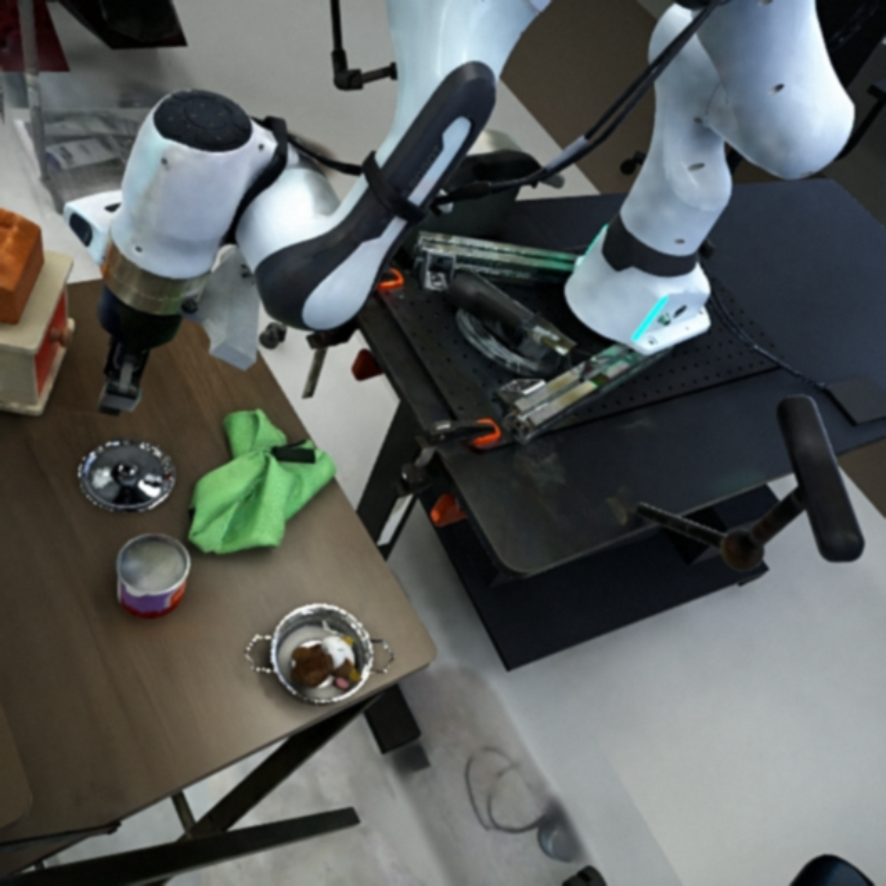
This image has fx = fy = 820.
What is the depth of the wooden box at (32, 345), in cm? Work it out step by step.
Physical span: about 18.0 cm
Opposite edges: (18, 412), (53, 252)
Span in the image = sqrt((53 - 18)^2 + (412 - 252)^2) = 164 px
Depth = focal length * physical span / span in the image = 820 * 18.0 / 164 = 90.0 cm
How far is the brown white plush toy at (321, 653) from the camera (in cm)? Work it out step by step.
Physical span: about 6.3 cm
Opposite edges: (292, 651), (354, 657)
Span in the image = sqrt((354 - 292)^2 + (657 - 651)^2) = 62 px
Depth = focal length * physical span / span in the image = 820 * 6.3 / 62 = 83.3 cm
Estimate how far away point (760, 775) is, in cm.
172.8
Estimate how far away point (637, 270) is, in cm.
104.1
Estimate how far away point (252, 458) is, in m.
0.918
